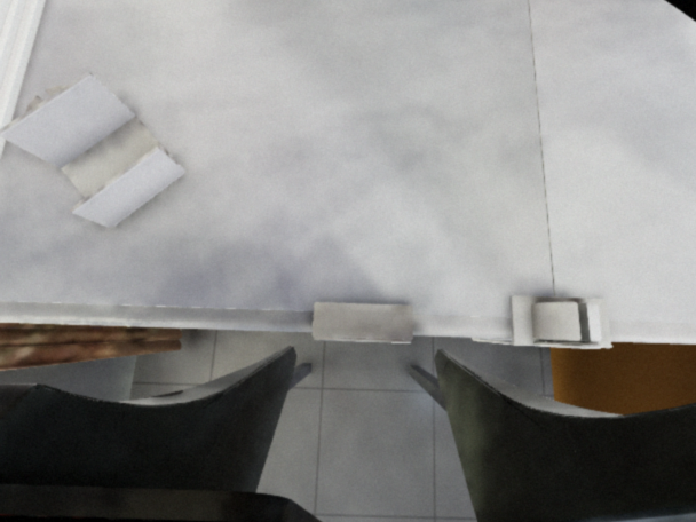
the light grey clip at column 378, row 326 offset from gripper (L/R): right: 0.8 cm
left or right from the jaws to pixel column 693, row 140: right
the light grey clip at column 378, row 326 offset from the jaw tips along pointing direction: 0.9 cm
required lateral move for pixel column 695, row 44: right
